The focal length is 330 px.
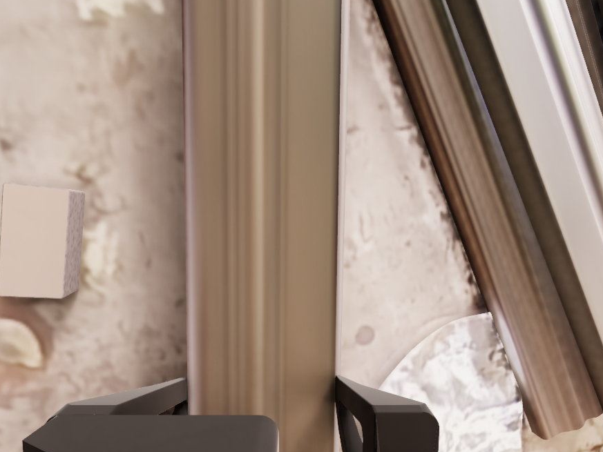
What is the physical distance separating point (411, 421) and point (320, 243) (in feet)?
0.289

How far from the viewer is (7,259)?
0.165 metres

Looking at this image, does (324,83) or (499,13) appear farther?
(499,13)

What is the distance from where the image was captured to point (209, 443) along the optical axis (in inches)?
3.46

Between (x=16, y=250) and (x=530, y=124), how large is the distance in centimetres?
30.2

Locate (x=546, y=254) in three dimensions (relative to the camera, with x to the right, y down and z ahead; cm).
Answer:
(17.6, 2.1, 24.2)

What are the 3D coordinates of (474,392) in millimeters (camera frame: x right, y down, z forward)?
(135, 131, 258)

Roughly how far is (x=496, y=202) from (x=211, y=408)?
22.4 cm

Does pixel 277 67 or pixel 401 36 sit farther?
pixel 401 36

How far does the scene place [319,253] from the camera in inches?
6.61

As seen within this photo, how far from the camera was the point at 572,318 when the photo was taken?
9.75 inches

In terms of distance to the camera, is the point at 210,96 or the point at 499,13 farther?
the point at 499,13

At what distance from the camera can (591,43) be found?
255 millimetres

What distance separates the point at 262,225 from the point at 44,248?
4.52 inches

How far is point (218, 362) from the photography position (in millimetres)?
159

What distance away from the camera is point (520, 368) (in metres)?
0.255

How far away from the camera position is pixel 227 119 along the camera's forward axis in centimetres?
15.5
